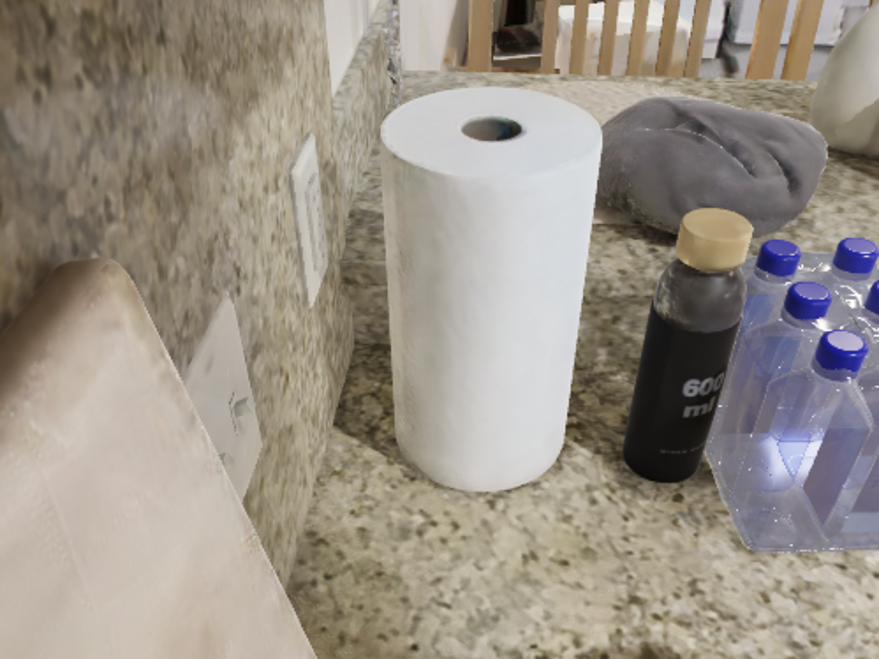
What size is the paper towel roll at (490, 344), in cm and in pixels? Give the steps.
Physical size ≈ 31.5 cm
Opposite edges: (490, 86), (490, 491)
Size in pixels = 491 − 86 = 405 px
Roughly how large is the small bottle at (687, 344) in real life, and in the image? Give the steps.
Physical size ≈ 23.0 cm
Opposite edges: (654, 480), (721, 210)
Size in pixels = √((721 − 654)² + (480 − 210)²) = 278 px
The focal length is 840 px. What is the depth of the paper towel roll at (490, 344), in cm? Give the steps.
Depth = focal length × physical size / size in pixels = 840 × 31.5 / 405 = 65.3 cm
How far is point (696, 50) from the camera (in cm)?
131.9
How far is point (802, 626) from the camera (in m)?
0.621
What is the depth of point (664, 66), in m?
1.338
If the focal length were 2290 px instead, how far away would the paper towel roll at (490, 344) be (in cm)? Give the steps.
Depth = focal length × physical size / size in pixels = 2290 × 31.5 / 405 = 178.1 cm
